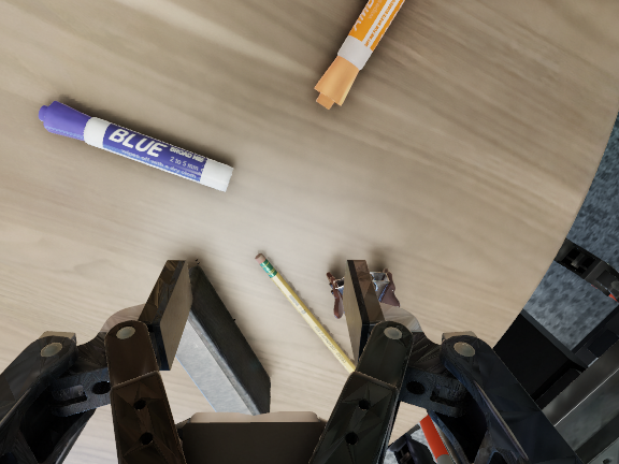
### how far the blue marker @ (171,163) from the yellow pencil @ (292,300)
13.5 centimeters

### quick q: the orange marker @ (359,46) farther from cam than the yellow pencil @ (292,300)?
No

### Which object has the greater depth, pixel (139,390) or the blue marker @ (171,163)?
The blue marker @ (171,163)

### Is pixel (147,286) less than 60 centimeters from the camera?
Yes

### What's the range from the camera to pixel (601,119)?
26.8 centimeters

